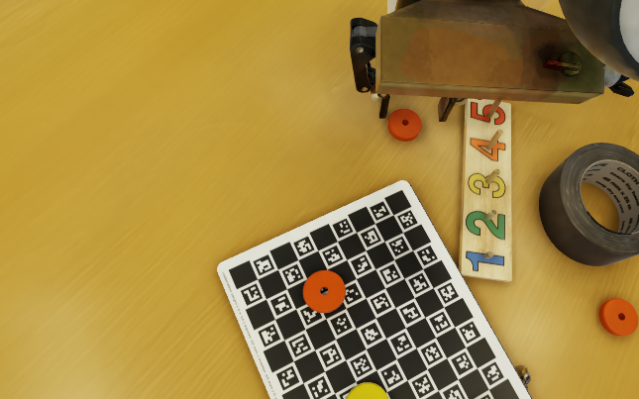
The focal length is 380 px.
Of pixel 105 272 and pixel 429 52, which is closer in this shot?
pixel 429 52

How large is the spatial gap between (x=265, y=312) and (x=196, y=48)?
12.07 inches

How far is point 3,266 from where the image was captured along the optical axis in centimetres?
37.5

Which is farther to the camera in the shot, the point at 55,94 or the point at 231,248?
the point at 55,94

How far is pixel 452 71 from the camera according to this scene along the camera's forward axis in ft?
0.672

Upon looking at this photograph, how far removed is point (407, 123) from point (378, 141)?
38 millimetres

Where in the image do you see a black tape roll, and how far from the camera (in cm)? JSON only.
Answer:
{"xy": [631, 180], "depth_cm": 34.6}

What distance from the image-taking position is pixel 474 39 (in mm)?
205

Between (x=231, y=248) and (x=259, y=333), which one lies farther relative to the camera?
(x=231, y=248)

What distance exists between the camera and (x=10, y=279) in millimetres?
370

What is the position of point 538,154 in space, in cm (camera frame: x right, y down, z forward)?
(25.3, -5.1, 40.2)

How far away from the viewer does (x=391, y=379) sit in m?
0.305

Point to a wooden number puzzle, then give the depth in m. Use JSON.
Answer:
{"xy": [492, 220], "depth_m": 0.362}

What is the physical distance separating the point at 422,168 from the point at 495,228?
0.329 ft

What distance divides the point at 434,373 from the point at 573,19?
27.8 centimetres

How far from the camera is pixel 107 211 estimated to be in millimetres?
393

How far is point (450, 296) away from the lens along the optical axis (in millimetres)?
325

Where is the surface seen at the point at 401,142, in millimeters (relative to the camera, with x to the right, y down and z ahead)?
(94, -62, 414)

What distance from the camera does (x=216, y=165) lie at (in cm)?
40.8

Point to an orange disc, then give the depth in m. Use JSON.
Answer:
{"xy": [333, 300], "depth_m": 0.328}
